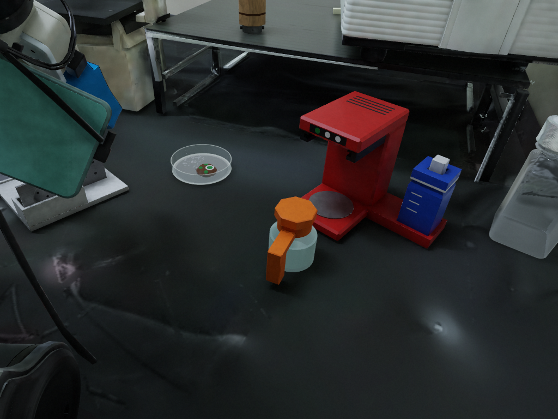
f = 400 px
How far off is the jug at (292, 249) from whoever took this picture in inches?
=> ~17.2 inches.
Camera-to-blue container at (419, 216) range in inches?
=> ~19.6 inches.
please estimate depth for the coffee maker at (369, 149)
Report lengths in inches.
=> ~18.0 inches.
